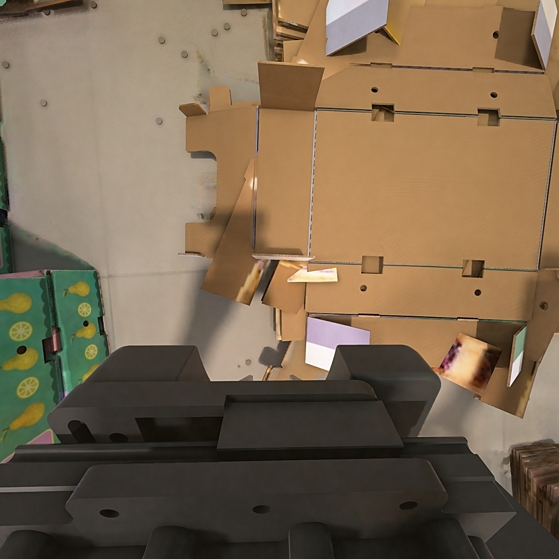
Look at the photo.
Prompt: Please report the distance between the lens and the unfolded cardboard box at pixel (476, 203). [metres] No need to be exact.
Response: 0.36 meters

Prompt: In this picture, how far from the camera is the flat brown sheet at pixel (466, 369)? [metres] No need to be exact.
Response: 0.36 meters

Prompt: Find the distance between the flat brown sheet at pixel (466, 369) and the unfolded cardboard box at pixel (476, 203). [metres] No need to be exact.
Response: 0.28 meters

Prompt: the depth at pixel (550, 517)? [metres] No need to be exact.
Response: 0.39 meters

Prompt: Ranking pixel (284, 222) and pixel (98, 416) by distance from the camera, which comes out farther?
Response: pixel (284, 222)

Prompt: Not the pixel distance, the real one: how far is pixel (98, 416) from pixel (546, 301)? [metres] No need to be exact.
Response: 0.61 meters

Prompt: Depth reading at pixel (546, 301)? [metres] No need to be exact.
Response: 0.38 meters

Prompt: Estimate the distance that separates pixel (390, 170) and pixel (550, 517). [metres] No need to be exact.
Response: 0.69 meters

